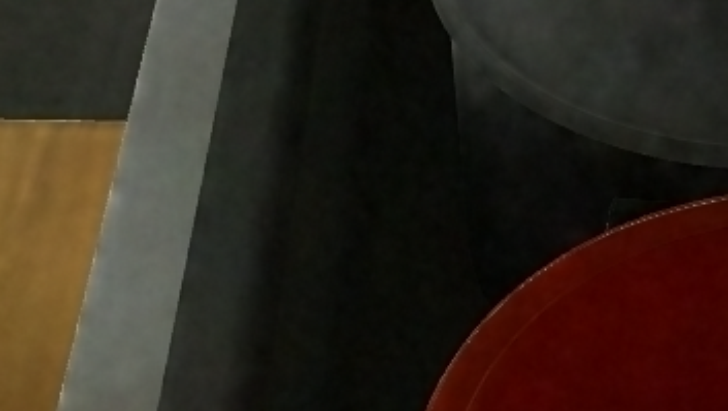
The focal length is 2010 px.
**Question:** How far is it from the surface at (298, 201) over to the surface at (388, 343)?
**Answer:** Roughly 7.1 centimeters.

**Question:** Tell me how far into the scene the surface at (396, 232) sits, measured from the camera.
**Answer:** The camera is 46.3 centimeters from the surface at (396, 232).

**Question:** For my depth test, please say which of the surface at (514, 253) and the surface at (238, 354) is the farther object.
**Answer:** the surface at (514, 253)

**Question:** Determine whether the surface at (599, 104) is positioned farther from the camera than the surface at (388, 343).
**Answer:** no

